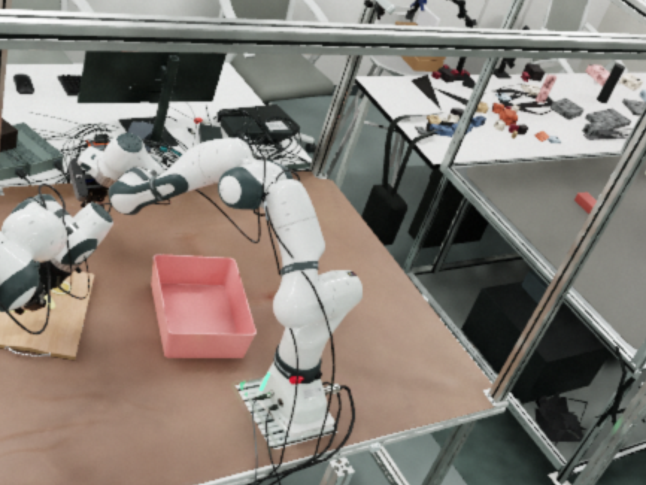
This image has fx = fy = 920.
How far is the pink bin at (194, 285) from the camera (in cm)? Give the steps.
True span ≈ 25.7 cm
Opposite edges: (155, 305), (248, 305)
Span in the image = 248 - 155 = 93 px
Distance from the camera = focal length × true span / span in the image = 920 × 25.7 / 93 = 254.2 cm
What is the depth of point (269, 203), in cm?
223.9
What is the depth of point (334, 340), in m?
2.72
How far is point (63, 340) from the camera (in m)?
2.38
